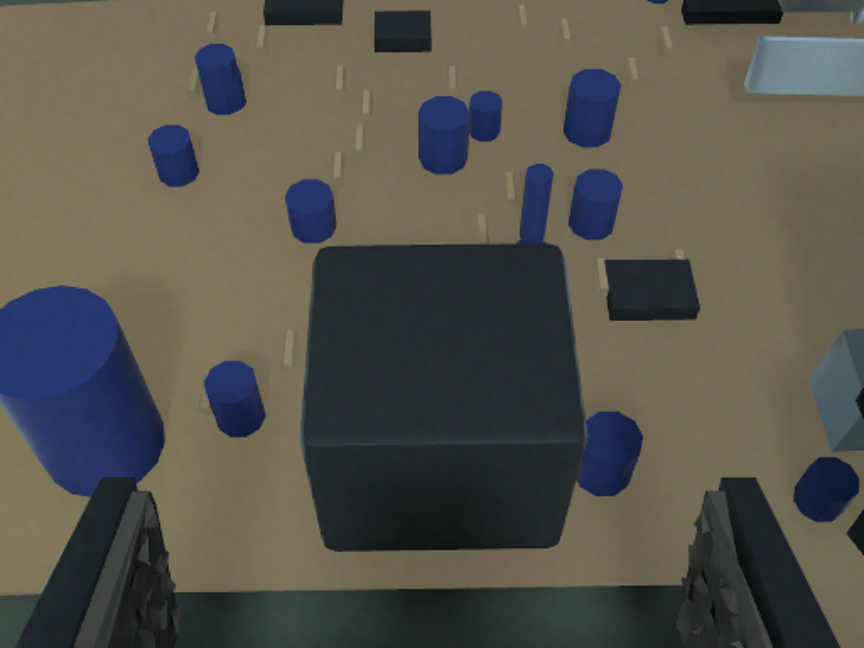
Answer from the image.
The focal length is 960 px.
Input: So is the surface at <316, 80> closer to the fingertips, or the surface at <380, 284>?
Output: The surface at <380, 284>
Input: Is the surface at <665, 135> less than 80 millimeters away from the gripper tips or not?
Output: No
